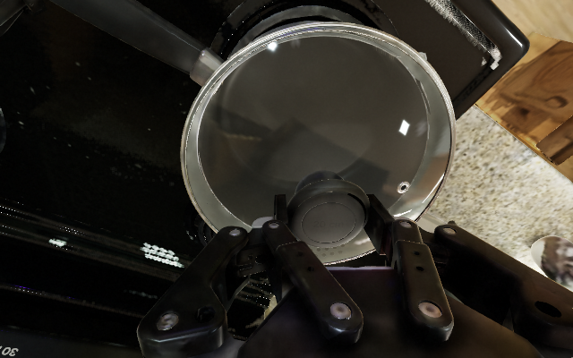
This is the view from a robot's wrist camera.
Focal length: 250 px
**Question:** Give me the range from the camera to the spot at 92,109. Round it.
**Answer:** About 30 centimeters from the camera.

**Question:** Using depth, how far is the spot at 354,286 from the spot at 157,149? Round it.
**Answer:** 32 centimeters

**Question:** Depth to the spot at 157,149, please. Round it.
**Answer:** The depth is 33 centimeters.

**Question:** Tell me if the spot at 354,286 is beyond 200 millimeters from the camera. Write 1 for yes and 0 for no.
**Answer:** 0

